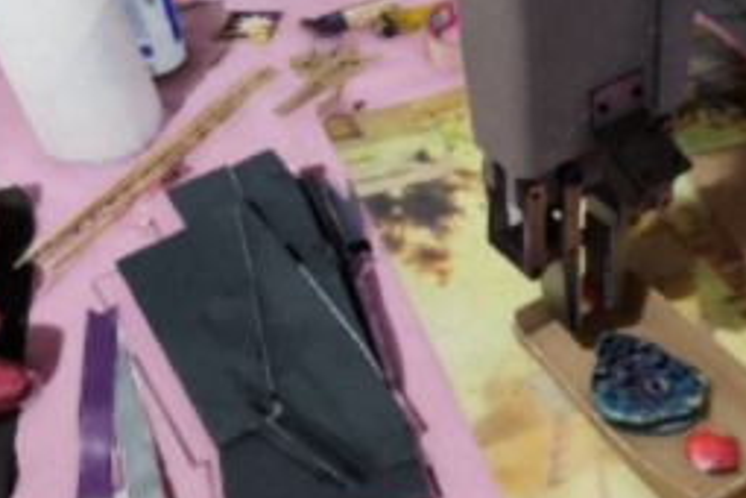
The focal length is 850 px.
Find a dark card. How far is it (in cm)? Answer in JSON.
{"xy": [194, 323], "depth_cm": 47.9}
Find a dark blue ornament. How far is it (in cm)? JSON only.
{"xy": [650, 399], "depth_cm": 41.7}
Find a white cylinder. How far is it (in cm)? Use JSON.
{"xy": [77, 13], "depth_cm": 56.0}
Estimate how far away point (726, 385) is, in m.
0.433
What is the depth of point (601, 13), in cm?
31.6
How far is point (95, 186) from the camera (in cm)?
60.9
